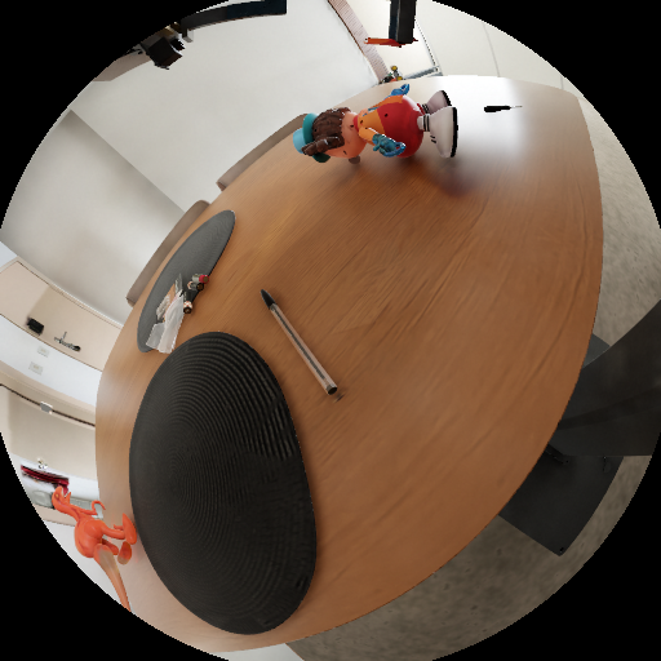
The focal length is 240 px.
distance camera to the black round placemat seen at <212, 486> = 17 cm
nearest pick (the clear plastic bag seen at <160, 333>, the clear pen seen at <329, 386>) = The clear pen
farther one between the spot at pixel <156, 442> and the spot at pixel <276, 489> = The spot at pixel <156, 442>
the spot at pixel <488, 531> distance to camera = 50 cm
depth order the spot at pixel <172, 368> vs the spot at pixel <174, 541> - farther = The spot at pixel <172, 368>
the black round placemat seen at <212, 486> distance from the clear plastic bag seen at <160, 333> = 30 cm
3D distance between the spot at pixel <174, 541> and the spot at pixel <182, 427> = 16 cm
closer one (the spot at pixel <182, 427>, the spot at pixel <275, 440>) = The spot at pixel <275, 440>
